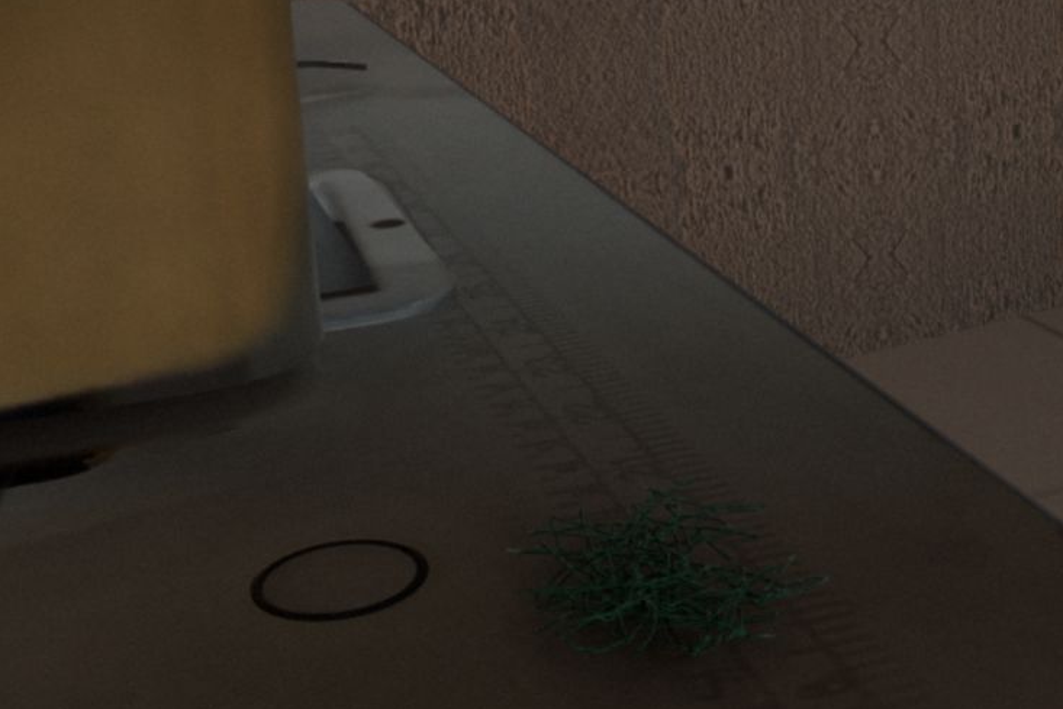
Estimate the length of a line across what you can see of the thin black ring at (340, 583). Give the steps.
True size: about 2.4 cm
Edge pixels: (251, 594), (427, 564)
Apparent size = sqrt((427 - 251)^2 + (594 - 564)^2) = 179 px
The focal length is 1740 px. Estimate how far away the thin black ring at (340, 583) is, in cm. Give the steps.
Depth = focal length * true size / apparent size = 1740 * 2.4 / 179 = 23.3 cm
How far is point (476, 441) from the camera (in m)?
0.282
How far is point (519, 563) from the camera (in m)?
0.240
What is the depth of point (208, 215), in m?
0.273
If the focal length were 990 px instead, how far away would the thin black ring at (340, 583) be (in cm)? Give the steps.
Depth = focal length * true size / apparent size = 990 * 2.4 / 179 = 13.3 cm
